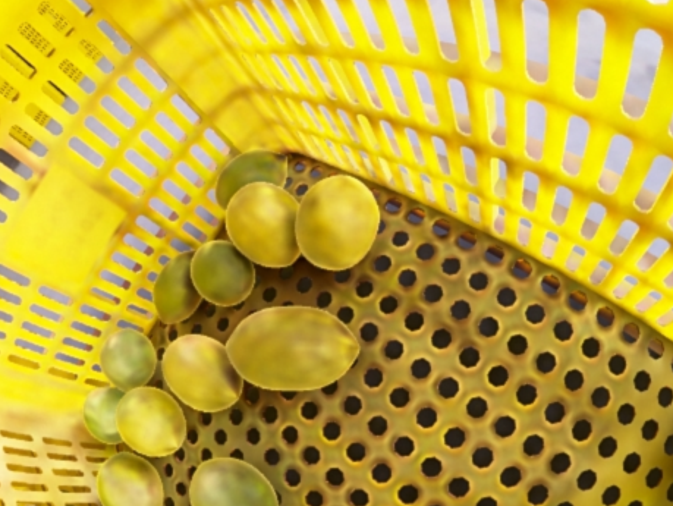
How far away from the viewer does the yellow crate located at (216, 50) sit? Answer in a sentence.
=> The yellow crate located at (216, 50) sits about 20.2 centimetres away.
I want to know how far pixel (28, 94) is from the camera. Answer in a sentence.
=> I'd estimate 13.3 centimetres.
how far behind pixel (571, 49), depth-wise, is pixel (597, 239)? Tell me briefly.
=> Estimated 5.6 centimetres.
